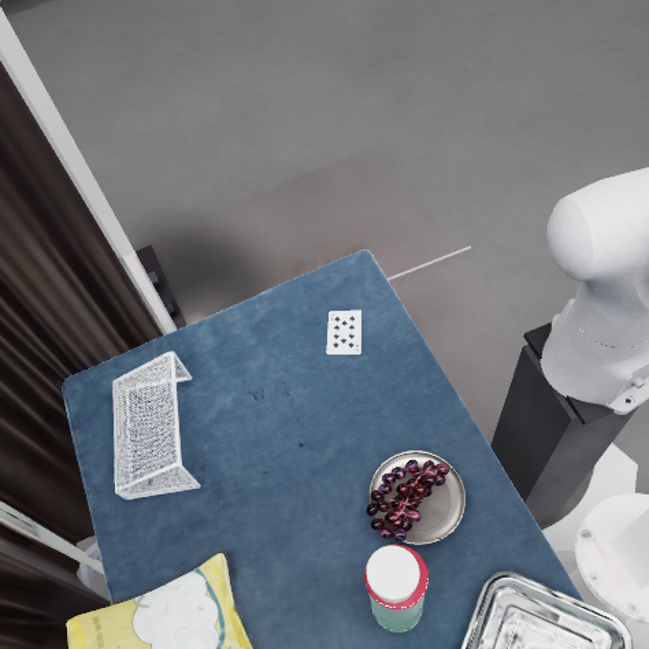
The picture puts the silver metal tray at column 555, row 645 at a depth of 31.8 inches.
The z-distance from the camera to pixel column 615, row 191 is 27.3 inches.
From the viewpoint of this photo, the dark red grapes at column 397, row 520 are 34.5 inches away.
